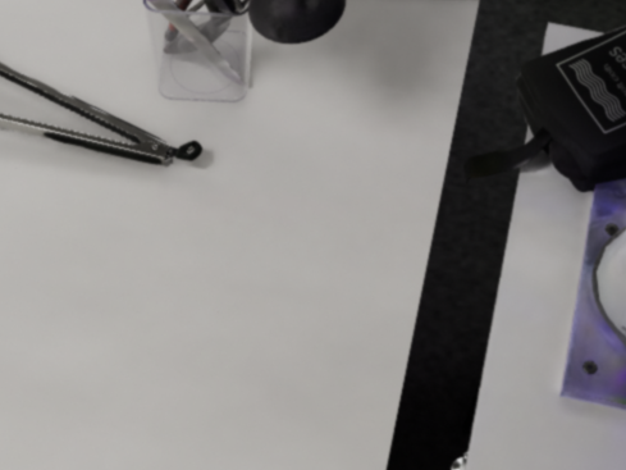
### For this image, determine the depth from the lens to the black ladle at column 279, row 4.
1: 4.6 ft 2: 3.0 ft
1

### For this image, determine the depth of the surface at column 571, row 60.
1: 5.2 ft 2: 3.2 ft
1

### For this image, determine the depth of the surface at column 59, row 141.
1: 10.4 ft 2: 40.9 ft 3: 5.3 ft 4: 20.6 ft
3

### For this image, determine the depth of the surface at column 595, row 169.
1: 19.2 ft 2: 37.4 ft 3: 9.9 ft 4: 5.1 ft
4

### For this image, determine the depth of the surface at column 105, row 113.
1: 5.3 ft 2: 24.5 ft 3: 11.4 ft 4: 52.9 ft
1

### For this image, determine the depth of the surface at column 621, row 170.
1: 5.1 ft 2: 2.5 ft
1

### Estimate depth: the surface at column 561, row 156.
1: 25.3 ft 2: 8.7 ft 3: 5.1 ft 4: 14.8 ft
3

